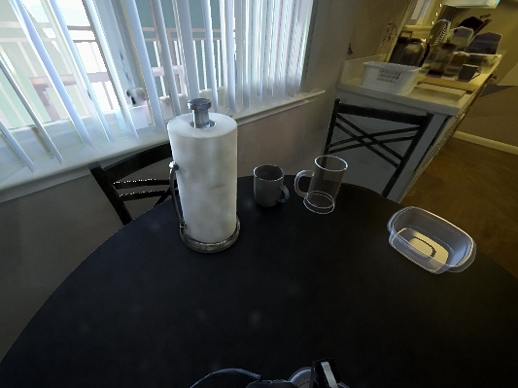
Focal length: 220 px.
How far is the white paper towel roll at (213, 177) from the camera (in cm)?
45.5
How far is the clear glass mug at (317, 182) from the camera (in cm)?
65.6
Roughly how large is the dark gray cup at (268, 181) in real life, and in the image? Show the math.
True span ≈ 12.7 cm
Endpoints: (264, 164), (274, 205)
Span in the image = √((274 − 264)² + (205 − 164)²) = 42 px
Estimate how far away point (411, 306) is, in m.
0.453
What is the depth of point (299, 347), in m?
0.388
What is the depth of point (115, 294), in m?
0.448
